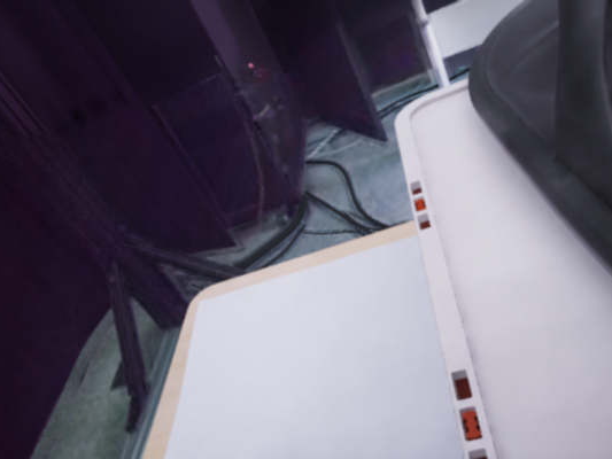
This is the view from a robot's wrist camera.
lens-to-surface at [356, 356] distance: 41.9 cm
the surface at [252, 347] distance from lens: 47.9 cm
the surface at [519, 348] z distance from camera: 16.5 cm
the surface at [168, 435] depth from viewpoint: 46.8 cm
direct distance the surface at [585, 306]–the surface at [519, 348]: 2.4 cm
depth of the surface at [585, 306]: 16.7 cm
the surface at [198, 425] distance from lens: 43.6 cm
